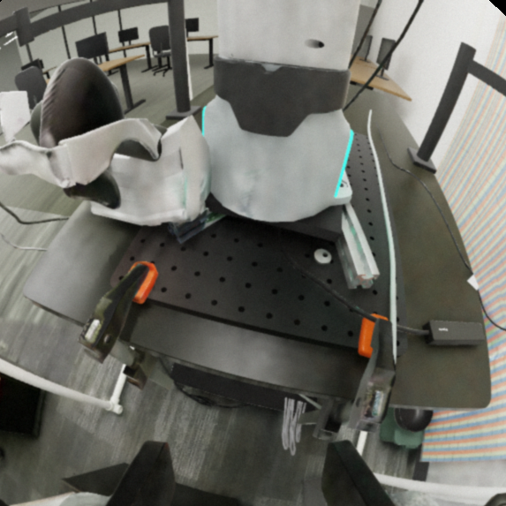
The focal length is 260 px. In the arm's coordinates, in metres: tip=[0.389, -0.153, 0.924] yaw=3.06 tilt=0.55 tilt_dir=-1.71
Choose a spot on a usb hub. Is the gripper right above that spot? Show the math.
Usb hub: pixel (462, 335)
Where the gripper would land: (237, 427)
Gap right in the picture ≈ 0.243 m
Gap up in the picture ≈ 0.073 m
Picture right, in the arm's axes = (cos(yaw), sin(yaw)) = (cos(3.06), sin(3.06)) = (-0.997, 0.082)
Picture up, in the arm's axes = (-sin(yaw), cos(yaw)) = (-0.082, -0.997)
Move = gap right × picture right + gap up × picture up = 0.243 × (-0.997, 0.082) + 0.073 × (-0.082, -0.997) = (-0.248, -0.053) m
New position = tip + move = (0.389, -0.153) + (-0.248, -0.053) = (0.141, -0.206) m
Distance to move = √((-0.248)² + (-0.053)²) = 0.254 m
Lined up (within 0.02 m)? 0.254 ≥ 0.02, so no
